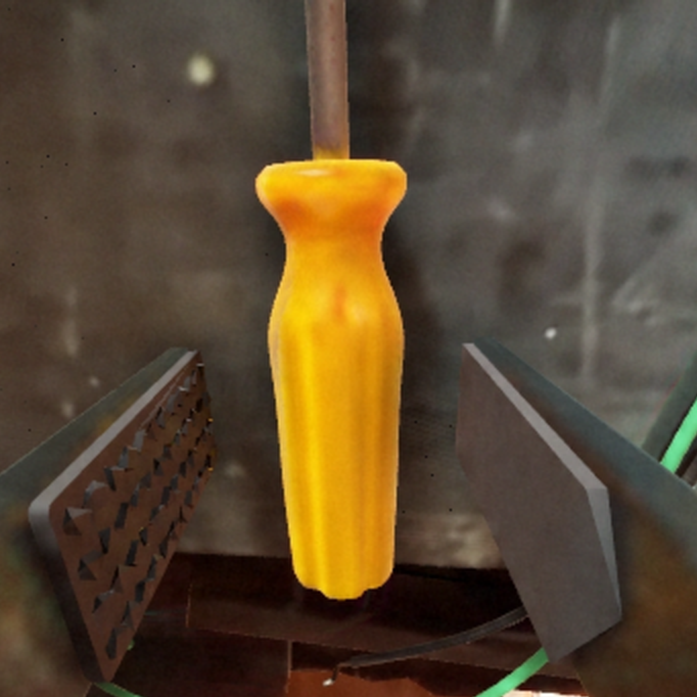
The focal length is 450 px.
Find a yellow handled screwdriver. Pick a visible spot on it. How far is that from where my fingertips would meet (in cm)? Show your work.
Where the fingertips would meet: pixel (334, 403), depth ≈ 9.3 cm
Yellow handled screwdriver: pixel (319, 381), depth ≈ 7.5 cm
Forward = object depth − fingertip depth = 7.5 − 9.3 = -1.8 cm
Right of the fingertips ≈ -0.2 cm
Down from the fingertips ≈ -0.4 cm
Distance = √(forward² + right² + down²) = √((-1.8)² + (-0.2)² + (-0.4)²) = 1.9 cm
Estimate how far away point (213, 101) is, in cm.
8.1
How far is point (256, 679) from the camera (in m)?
0.264
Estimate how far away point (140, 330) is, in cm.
9.7
